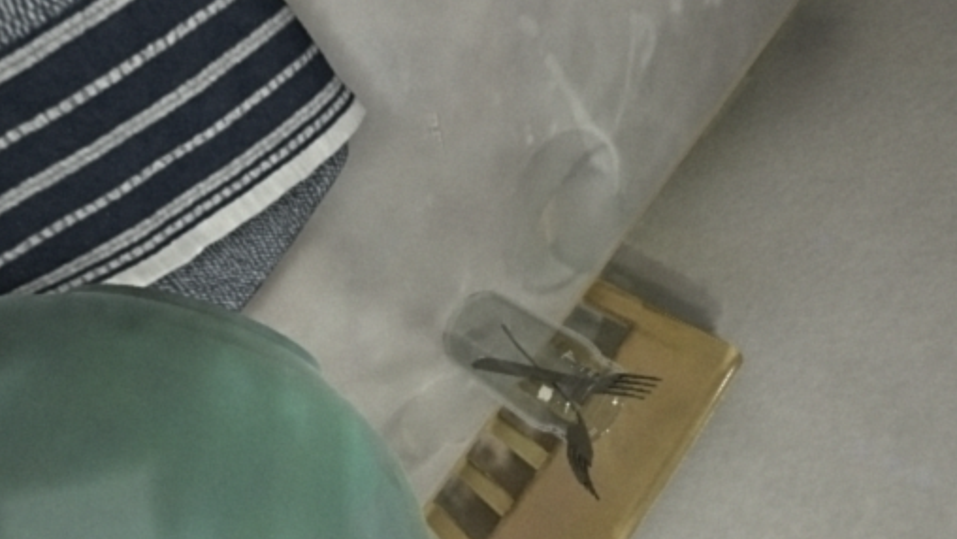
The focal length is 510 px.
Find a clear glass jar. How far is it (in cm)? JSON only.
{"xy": [519, 362], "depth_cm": 37.3}
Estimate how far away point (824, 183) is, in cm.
66.8
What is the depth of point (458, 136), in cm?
37.6
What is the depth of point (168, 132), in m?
0.229
